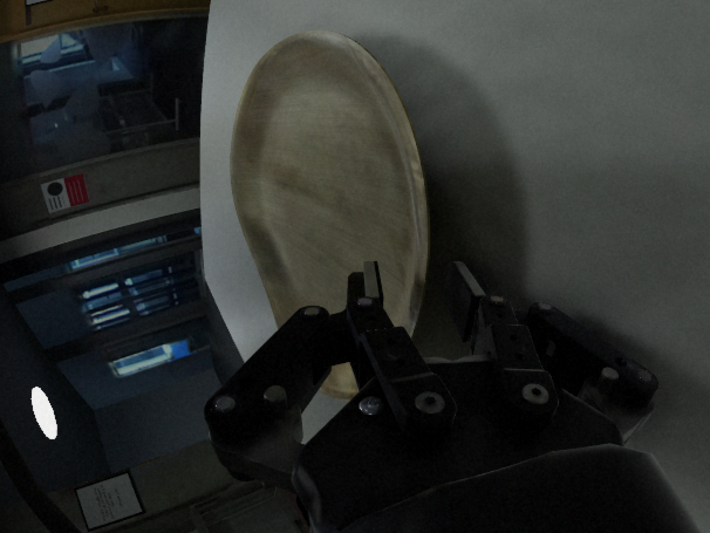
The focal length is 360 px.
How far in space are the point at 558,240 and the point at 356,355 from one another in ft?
0.291

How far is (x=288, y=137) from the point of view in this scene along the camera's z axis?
0.269 meters

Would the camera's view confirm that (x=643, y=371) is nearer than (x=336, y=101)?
Yes

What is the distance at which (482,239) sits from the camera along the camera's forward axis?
0.156 metres

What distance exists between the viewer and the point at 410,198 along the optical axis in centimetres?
16.9

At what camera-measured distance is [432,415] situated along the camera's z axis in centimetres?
6.8

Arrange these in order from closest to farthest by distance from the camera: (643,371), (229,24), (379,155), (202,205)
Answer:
(643,371) < (379,155) < (229,24) < (202,205)

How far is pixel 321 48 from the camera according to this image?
0.594ft

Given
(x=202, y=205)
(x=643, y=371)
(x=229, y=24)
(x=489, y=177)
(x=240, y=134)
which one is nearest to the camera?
(x=643, y=371)

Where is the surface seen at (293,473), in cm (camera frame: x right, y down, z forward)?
(-1.3, 4.4, 6.8)

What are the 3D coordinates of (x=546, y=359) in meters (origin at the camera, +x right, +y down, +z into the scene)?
(0.075, 0.036, 0.125)

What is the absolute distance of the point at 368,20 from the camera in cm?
17.2

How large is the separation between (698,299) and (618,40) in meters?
0.091

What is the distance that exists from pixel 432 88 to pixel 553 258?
94 mm

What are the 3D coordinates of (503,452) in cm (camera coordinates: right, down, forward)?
(3.3, 4.1, 6.7)

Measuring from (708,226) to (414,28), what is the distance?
152 millimetres

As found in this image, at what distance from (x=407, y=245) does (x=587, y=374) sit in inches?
4.31

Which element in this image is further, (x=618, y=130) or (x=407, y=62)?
(x=407, y=62)

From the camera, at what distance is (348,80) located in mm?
187

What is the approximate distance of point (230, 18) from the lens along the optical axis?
1.074ft

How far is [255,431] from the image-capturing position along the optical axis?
82 mm

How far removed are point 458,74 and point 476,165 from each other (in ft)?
0.139

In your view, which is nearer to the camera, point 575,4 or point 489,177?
point 575,4
